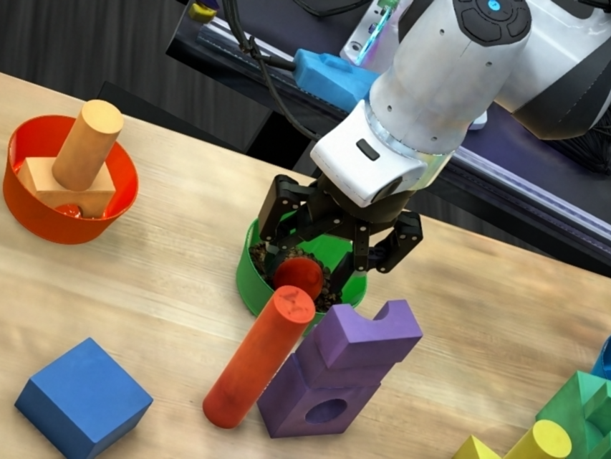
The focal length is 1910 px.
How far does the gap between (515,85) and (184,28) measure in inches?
24.28

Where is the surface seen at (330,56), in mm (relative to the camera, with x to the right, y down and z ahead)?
(22, -148, 1637)

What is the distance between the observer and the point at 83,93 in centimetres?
328.2

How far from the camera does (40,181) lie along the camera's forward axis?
163.7 cm

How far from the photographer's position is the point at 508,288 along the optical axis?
1886mm

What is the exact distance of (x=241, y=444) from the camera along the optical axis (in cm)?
160.4

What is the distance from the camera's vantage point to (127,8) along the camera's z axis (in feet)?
11.410

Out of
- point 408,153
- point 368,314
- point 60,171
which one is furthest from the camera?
point 368,314

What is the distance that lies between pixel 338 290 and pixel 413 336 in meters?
0.167

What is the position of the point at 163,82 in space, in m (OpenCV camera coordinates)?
(-0.252, -0.262, 3.391)

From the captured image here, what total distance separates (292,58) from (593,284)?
0.420m

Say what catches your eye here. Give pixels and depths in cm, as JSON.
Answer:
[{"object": "purple block", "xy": [281, 404], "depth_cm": 160.6}, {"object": "red cylinder block", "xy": [282, 338], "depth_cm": 151.7}, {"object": "blue block", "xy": [79, 381], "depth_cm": 152.0}, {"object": "light orange cylinder", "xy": [91, 143], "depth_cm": 160.5}]

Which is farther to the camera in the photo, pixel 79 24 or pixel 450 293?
pixel 79 24

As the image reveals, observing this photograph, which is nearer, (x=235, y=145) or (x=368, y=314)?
(x=368, y=314)

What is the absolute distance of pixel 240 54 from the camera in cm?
208.9

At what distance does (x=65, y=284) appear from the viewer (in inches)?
64.24

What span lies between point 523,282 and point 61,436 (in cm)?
58.0

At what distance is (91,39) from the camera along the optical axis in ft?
11.087
